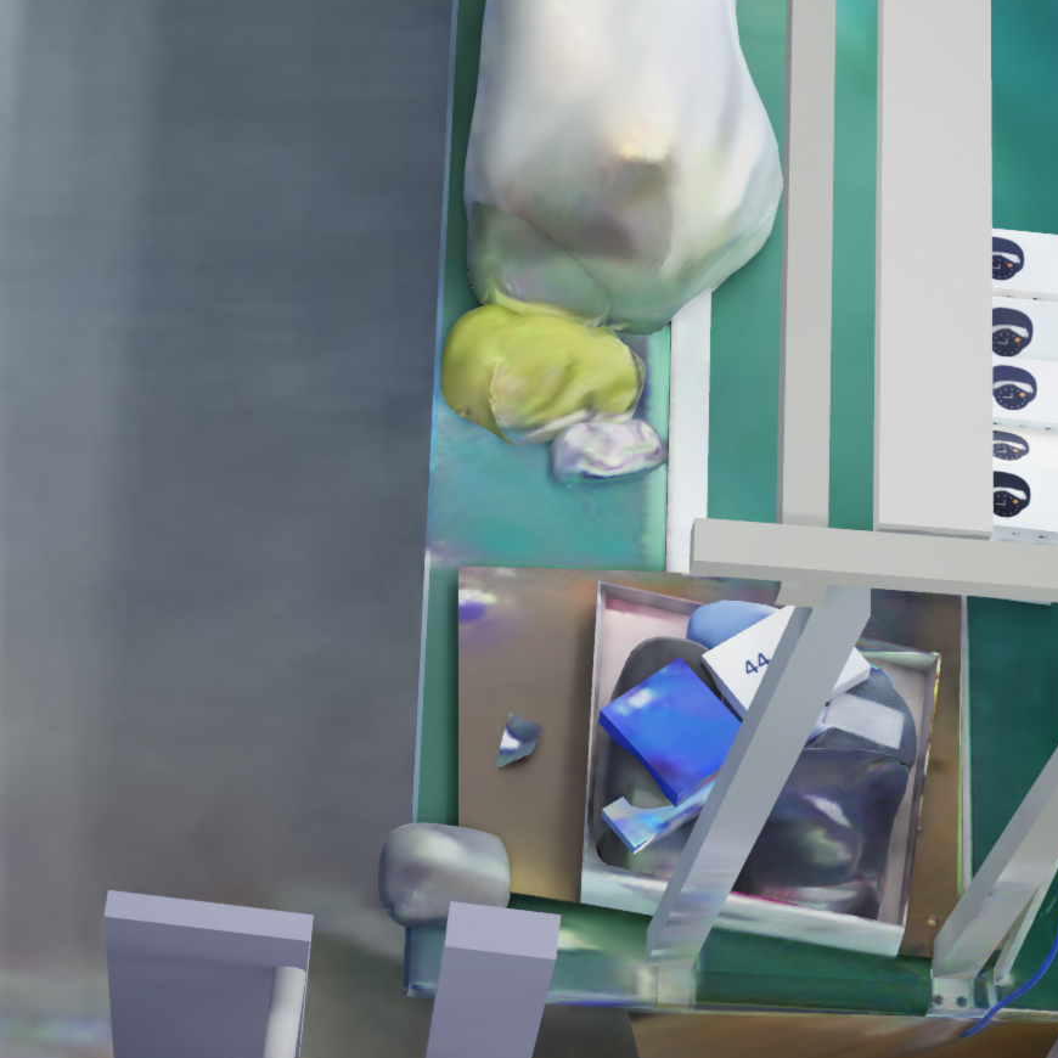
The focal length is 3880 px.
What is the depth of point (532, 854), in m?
4.343
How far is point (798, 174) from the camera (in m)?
3.496
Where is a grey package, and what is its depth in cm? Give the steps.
Position in the image: (411, 899)
Opposite edges: (378, 875), (509, 875)
Apparent span = 509 - 378 = 131 px
Real span ≈ 14.5 cm
Depth = focal length * real span / apparent span = 3880 * 14.5 / 131 = 429.5 cm
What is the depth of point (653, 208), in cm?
450.9
